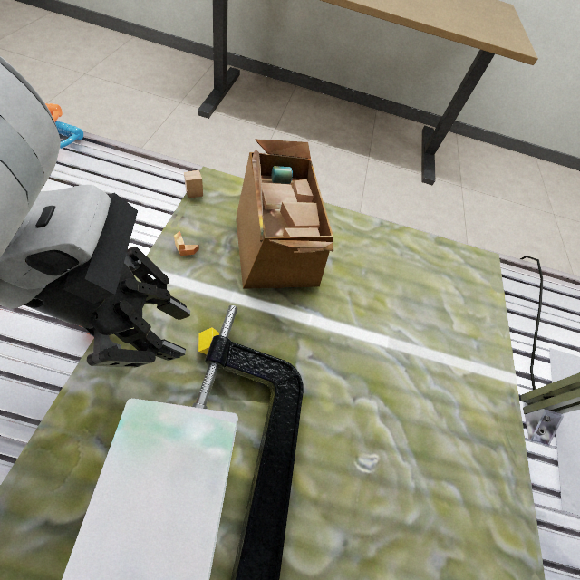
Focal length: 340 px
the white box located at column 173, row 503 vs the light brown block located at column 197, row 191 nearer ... the white box
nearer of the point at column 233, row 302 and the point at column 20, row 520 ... the point at column 20, row 520
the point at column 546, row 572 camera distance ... 38.8 cm
